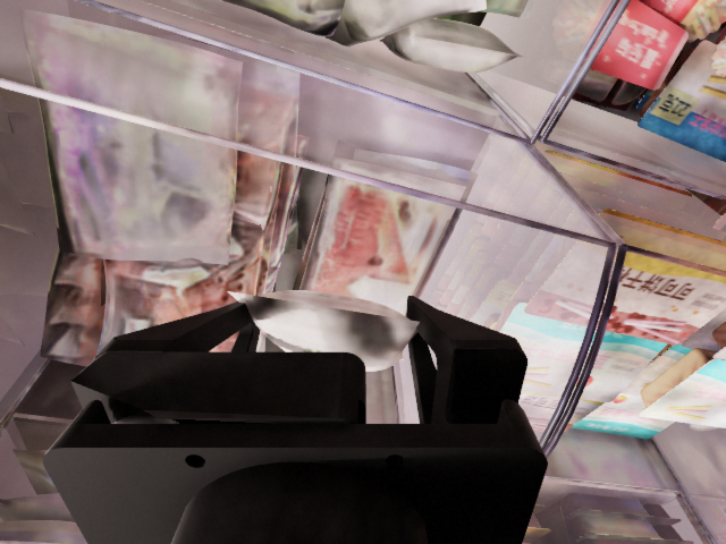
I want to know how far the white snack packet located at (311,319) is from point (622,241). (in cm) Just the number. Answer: 13.6
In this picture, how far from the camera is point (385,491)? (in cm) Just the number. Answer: 8.0
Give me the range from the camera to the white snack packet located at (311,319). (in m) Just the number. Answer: 0.157
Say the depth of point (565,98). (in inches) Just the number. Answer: 8.6
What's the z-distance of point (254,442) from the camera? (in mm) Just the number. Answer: 78
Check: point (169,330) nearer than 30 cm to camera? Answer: yes
